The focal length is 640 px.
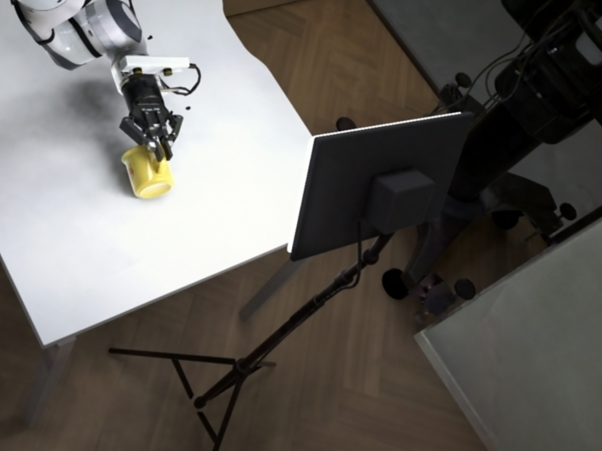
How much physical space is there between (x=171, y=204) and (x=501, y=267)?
5.930ft

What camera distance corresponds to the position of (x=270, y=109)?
163.4 centimetres

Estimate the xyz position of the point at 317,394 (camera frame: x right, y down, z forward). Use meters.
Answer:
(0.054, 0.556, 2.113)

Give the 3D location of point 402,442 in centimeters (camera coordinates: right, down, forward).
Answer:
(34.0, 72.9, 215.8)

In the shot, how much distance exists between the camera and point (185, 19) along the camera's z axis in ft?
5.441

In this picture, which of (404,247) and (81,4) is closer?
(81,4)

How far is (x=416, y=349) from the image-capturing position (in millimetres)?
2363

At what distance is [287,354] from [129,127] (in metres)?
1.121

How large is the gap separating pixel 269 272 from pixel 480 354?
774mm

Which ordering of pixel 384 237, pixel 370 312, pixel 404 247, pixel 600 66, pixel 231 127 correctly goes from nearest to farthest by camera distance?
pixel 384 237 < pixel 231 127 < pixel 600 66 < pixel 370 312 < pixel 404 247

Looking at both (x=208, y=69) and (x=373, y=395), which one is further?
(x=373, y=395)

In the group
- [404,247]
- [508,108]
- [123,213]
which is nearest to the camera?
[123,213]

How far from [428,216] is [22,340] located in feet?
4.142

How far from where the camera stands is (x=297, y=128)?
164.0 cm

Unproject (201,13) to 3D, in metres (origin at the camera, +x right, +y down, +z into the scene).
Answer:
(-0.265, -0.566, 1.693)

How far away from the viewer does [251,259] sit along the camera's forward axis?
1402 mm

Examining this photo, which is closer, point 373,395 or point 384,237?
point 384,237

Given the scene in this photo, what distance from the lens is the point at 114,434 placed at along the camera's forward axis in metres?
1.799

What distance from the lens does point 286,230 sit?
4.827ft

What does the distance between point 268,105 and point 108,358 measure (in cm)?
89.0

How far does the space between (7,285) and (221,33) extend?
37.86 inches

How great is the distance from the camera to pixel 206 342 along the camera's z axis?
2.040 m

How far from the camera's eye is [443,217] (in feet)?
7.868
